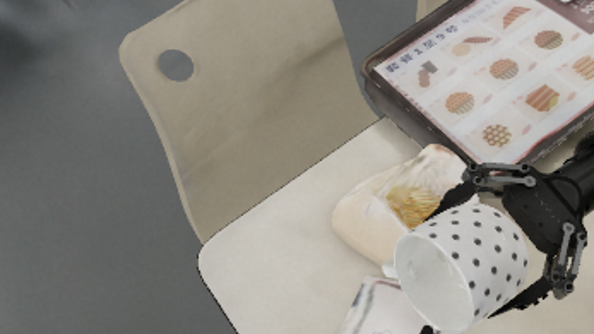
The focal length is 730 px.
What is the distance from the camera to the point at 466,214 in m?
0.588

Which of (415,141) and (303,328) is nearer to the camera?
(303,328)

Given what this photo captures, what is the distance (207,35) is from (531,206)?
0.624 m

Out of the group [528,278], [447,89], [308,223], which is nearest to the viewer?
[528,278]

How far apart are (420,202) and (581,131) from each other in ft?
0.820

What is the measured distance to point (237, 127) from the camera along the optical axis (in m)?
1.229

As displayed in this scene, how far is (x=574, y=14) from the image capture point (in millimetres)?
1048

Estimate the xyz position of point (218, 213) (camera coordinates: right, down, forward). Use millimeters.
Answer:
(-140, 82, 1308)

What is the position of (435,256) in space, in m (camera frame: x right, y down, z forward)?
(0.124, 0.080, 0.647)

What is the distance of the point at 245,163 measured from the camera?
1.301 m

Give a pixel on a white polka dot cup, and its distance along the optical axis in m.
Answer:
[456, 244], 0.562 m

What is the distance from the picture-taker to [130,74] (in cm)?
103.1

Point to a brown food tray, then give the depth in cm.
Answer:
(384, 100), 100.0 cm

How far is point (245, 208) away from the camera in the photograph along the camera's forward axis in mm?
1334

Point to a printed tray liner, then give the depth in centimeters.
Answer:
(505, 89), 99.1 centimeters

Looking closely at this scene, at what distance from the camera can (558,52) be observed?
1.010 meters

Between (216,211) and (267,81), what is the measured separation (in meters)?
0.256

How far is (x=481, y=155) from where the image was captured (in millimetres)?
941

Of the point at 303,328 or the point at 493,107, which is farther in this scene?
the point at 493,107

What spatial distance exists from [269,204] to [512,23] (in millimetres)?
452
